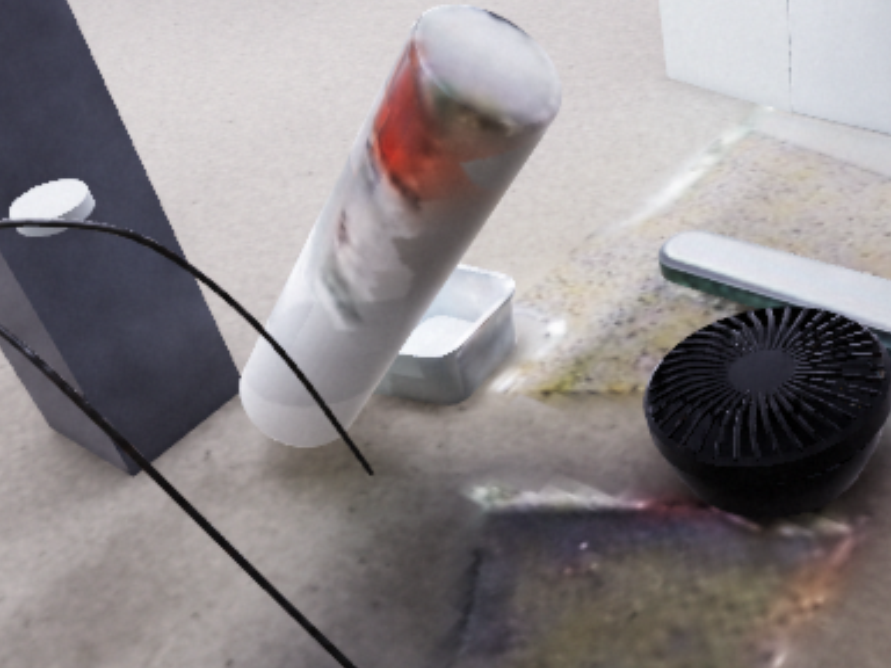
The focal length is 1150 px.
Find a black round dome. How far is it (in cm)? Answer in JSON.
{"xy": [799, 393], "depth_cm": 91.9}
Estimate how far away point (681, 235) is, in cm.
121.0
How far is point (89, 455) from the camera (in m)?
1.117
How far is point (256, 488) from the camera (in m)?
1.053
